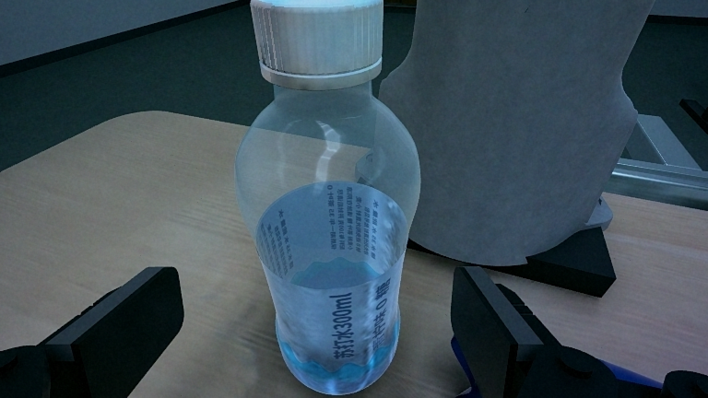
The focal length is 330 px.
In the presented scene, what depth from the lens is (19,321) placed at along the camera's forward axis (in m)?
0.193

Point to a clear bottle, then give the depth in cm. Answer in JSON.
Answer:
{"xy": [350, 175], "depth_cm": 8.2}

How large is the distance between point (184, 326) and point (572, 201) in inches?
9.32

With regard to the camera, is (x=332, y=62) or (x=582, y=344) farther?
(x=582, y=344)

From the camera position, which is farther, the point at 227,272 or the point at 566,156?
the point at 227,272

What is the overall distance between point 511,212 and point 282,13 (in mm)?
164

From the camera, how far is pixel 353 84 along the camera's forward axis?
3.04 inches

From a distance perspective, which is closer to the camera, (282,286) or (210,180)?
(282,286)

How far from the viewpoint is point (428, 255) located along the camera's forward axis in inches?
9.05

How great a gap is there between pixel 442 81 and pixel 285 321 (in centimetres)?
13.5

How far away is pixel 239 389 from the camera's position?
0.538 feet

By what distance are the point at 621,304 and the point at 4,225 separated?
1.435 ft

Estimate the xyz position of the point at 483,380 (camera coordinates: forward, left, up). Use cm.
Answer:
(7.9, -3.1, -4.3)

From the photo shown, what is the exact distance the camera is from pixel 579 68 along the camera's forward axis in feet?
0.472

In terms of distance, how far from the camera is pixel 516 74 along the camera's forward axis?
0.147 metres

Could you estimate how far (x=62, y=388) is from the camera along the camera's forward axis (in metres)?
0.064

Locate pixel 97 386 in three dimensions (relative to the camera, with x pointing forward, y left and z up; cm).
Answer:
(7.0, 5.4, -4.0)

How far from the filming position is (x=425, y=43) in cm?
17.2
